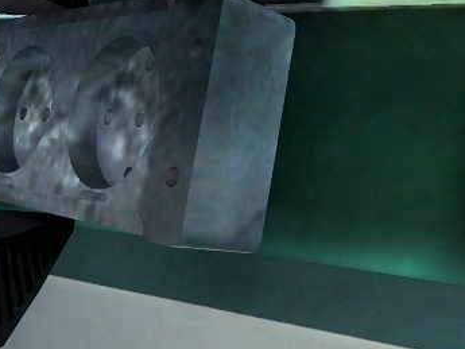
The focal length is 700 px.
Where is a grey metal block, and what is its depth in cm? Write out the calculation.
Pixel: (76, 112)
Edges: (60, 215), (94, 5)
Size in pixels = sqrt((94 - 60)^2 + (215 - 5)^2) = 213 px
Real size: about 5.5 cm
Distance = focal length * real size / size in pixels = 700 * 5.5 / 213 = 18.1 cm
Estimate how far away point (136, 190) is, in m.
0.148
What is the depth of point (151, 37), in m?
0.157
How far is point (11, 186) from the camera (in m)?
0.203
